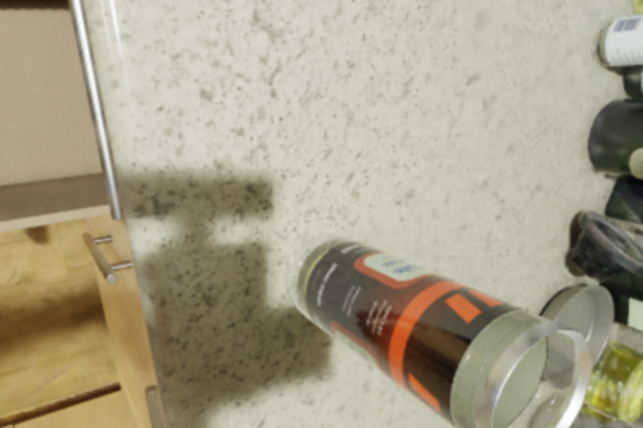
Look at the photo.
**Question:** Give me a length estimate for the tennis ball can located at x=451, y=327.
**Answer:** Tip to tip, the tennis ball can located at x=451, y=327 measures about 8.1 inches.

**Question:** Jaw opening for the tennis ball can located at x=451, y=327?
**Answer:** In reality, the tennis ball can located at x=451, y=327 is 2.7 inches wide.

